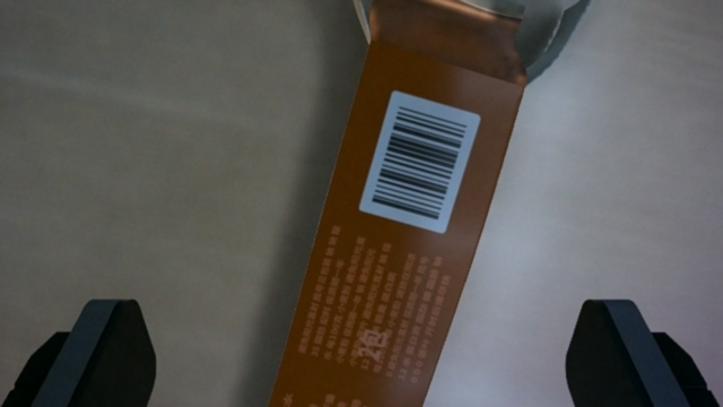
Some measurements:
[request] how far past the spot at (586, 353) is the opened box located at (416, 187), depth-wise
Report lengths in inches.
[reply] 3.1
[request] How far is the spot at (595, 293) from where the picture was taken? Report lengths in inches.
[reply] 9.3
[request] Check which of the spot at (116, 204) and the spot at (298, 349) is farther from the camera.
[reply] spot at (116, 204)
